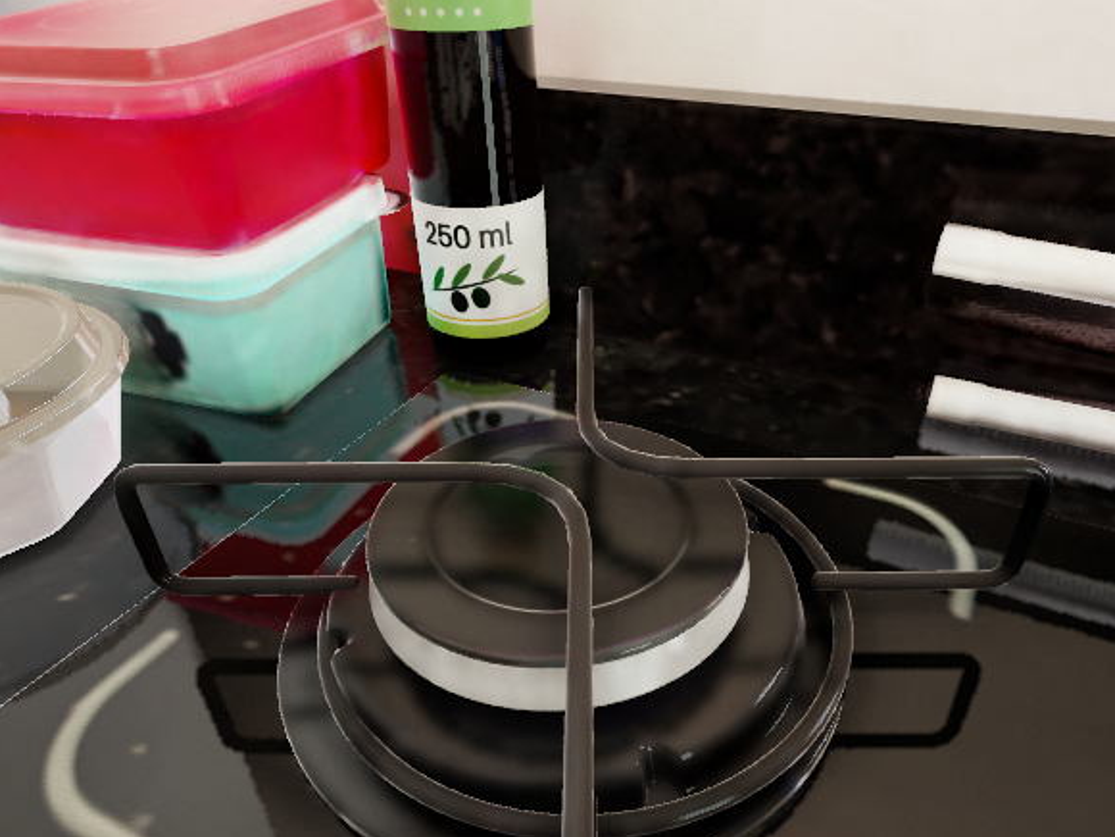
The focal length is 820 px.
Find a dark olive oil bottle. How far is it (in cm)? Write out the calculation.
Pixel: (479, 81)
Edge pixels: (403, 138), (539, 132)
Span in pixels = √((539 - 403)² + (138 - 132)²) = 136 px
Actual span ≈ 5.0 cm
Distance = focal length · actual span / span in pixels = 820 · 5.0 / 136 = 30.1 cm
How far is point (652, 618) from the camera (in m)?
0.17
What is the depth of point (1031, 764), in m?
0.18
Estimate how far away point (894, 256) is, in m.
0.29
